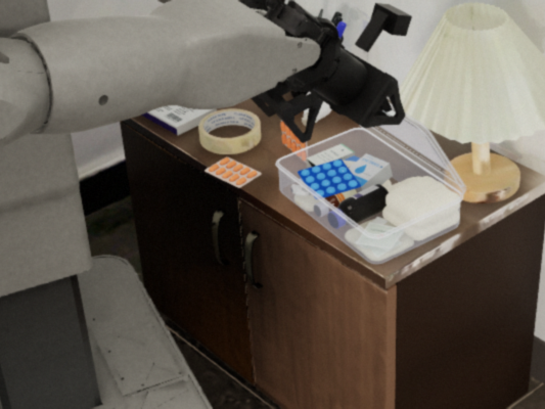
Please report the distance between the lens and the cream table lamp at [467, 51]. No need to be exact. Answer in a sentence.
The depth of the cream table lamp at [467, 51] is 1.4 m.
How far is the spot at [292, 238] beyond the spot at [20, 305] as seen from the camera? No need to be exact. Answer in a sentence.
The difference in camera distance, the spot at [292, 238] minus the spot at [20, 305], is 0.2 m.
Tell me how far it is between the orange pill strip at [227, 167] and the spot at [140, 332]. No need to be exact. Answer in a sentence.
The straight-line distance between the orange pill strip at [227, 167] and the spot at [140, 332] is 0.3 m.
